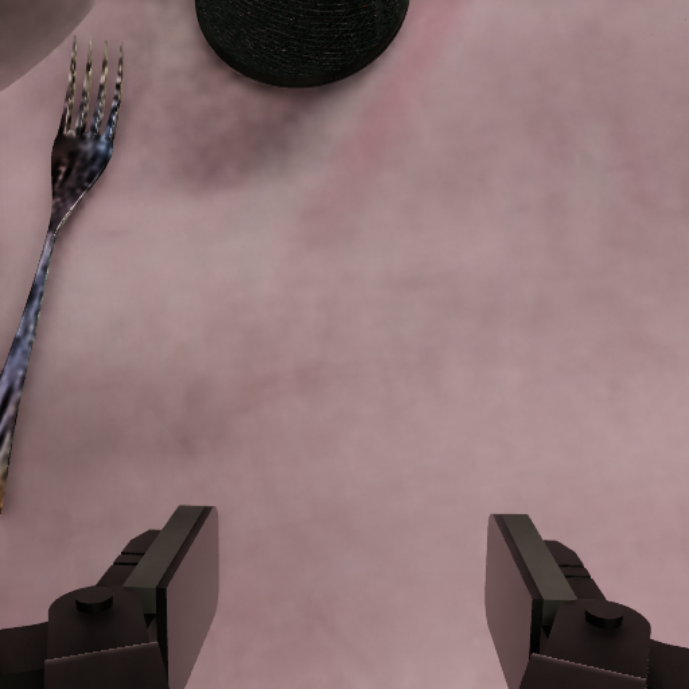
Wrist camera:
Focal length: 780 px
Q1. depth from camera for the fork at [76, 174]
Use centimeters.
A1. 29.4cm

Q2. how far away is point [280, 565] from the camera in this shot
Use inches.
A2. 10.1in

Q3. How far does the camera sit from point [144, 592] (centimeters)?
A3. 11.4cm

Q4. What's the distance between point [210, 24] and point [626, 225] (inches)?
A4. 6.6in

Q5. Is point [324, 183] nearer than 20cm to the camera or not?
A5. no

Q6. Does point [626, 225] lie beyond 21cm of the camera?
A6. yes

